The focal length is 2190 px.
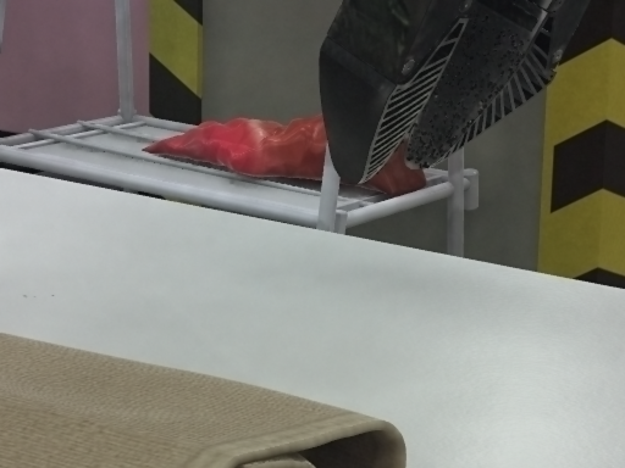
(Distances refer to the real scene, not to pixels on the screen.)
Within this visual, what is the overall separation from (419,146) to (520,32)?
0.167 feet

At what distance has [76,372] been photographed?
0.717m

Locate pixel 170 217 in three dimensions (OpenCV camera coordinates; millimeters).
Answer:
(-70, -8, 1078)

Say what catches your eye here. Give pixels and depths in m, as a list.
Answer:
- red bag (299,143): 2.636 m

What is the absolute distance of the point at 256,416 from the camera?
2.198 feet

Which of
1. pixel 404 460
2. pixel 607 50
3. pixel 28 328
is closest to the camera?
pixel 404 460

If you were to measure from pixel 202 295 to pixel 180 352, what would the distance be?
0.270ft

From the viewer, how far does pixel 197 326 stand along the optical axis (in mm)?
901

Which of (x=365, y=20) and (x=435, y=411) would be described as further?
(x=435, y=411)

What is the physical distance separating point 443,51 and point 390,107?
0.025m

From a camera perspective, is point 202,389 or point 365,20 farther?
point 202,389

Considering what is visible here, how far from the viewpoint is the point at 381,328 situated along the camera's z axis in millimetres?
903

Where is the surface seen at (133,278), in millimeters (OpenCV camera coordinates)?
(-79, 20, 969)

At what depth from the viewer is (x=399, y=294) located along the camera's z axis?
95.3cm

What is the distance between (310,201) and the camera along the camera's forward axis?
8.534 feet

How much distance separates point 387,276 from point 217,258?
0.265 ft

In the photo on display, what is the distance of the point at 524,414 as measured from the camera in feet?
2.627

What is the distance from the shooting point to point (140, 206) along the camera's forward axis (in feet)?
3.604
